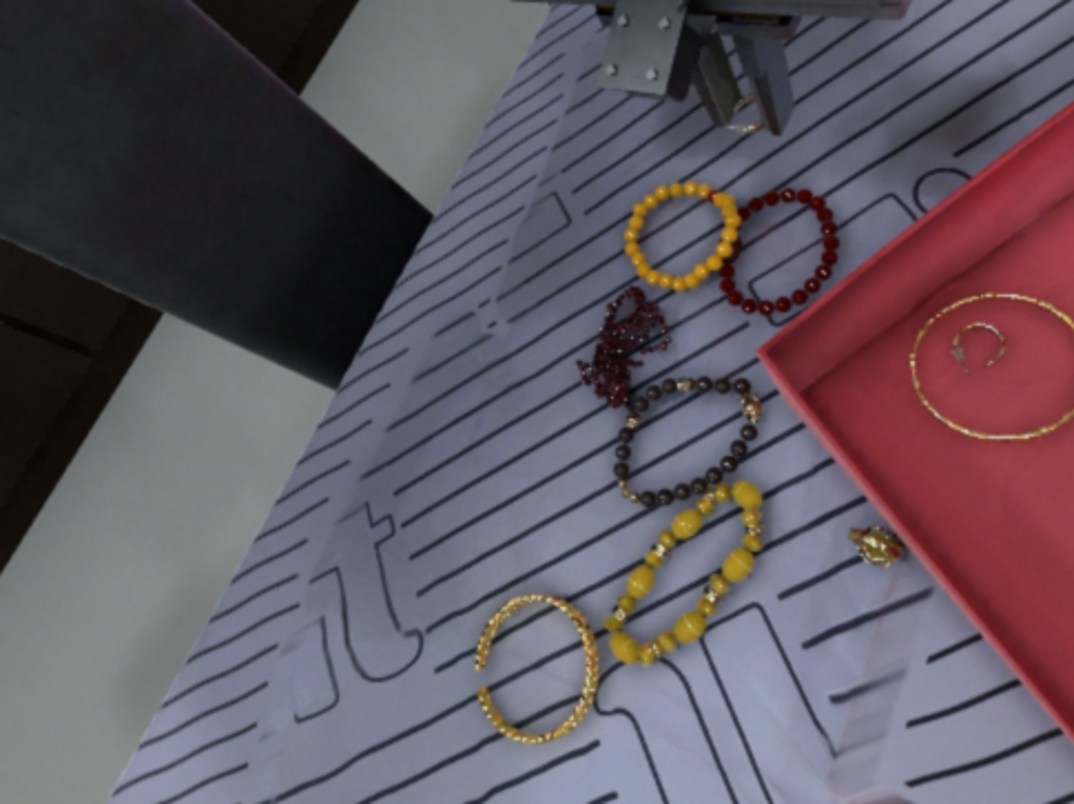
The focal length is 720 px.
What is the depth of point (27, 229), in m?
0.362
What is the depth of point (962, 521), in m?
0.268
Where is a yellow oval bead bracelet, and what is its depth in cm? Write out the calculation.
Location: (740, 561)
Edges: (622, 660), (754, 487)
Size in pixels = sqrt((754 - 622)^2 + (660 - 487)^2) = 218 px
Actual size ≈ 9.0 cm
Depth = focal length * actual size / size in pixels = 720 * 9.0 / 218 = 29.7 cm
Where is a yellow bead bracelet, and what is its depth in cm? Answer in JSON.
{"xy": [727, 213], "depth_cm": 35.4}
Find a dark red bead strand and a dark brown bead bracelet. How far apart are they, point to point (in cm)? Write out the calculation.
Dark red bead strand: at (621, 386), depth ≈ 34.4 cm
Dark brown bead bracelet: at (749, 402), depth ≈ 31.7 cm
Gap across the image ≈ 5.5 cm
Depth gap = 34.4 - 31.7 = 2.7 cm
Straight-line distance = sqrt(gap across the image^2 + depth gap^2) = sqrt(5.5^2 + 2.7^2) = 6.1 cm
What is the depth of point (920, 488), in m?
0.279
